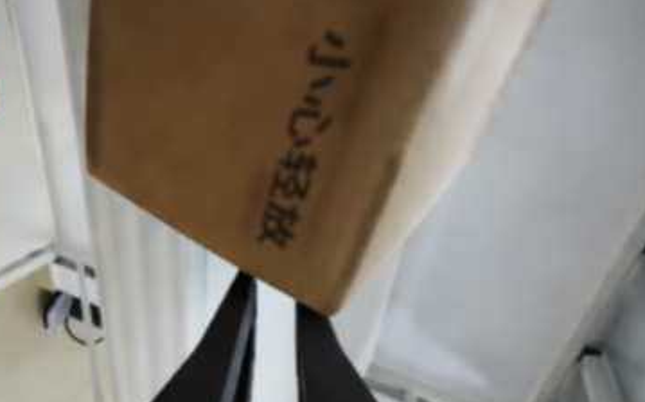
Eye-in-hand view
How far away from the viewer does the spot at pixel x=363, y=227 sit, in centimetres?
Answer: Approximately 7.6 cm.
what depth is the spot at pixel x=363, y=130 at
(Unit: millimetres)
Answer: Approximately 71 mm.
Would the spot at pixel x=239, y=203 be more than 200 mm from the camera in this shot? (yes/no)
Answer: No.
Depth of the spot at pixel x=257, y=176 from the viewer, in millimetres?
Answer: Approximately 81 mm.
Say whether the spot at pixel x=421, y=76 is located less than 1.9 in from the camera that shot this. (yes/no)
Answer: No.
